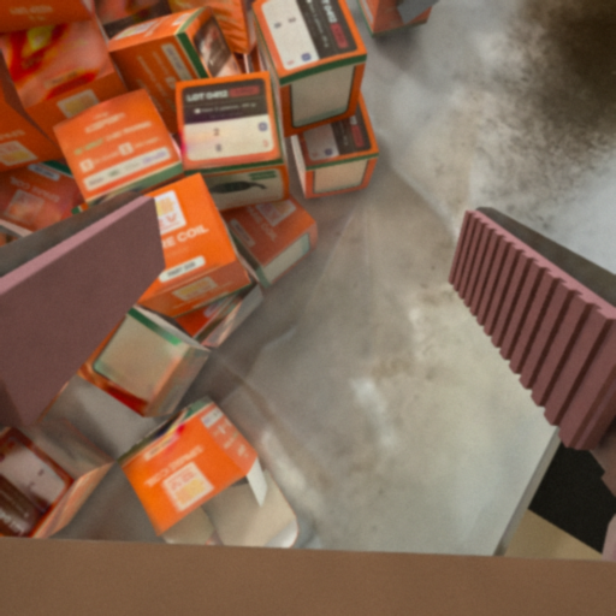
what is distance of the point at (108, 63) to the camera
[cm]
18.8
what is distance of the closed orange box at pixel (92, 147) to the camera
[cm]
17.9
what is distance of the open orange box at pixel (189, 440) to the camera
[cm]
20.3
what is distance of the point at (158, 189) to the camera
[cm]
17.7
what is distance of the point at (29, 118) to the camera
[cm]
20.1
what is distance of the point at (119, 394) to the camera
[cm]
20.9
